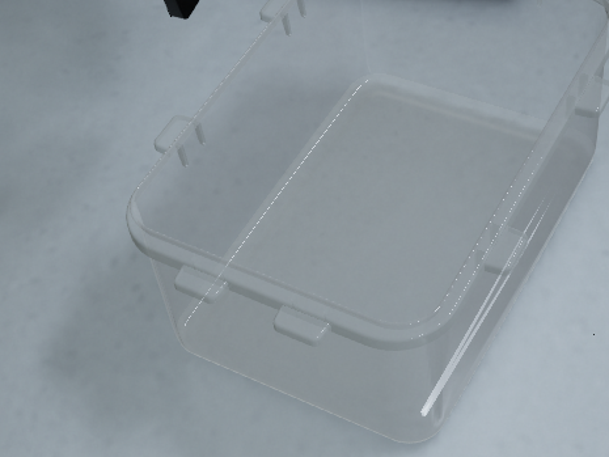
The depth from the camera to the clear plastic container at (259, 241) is 20.1 inches.
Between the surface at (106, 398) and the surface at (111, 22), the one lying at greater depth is the surface at (111, 22).
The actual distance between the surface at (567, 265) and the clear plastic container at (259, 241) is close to 4.7 inches.
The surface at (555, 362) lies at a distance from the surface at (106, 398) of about 6.5 inches.
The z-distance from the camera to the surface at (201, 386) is 18.5 inches.
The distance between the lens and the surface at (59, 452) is 18.0 inches.
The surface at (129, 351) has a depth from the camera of 19.1 inches.
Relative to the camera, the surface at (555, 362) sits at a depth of 18.1 inches.
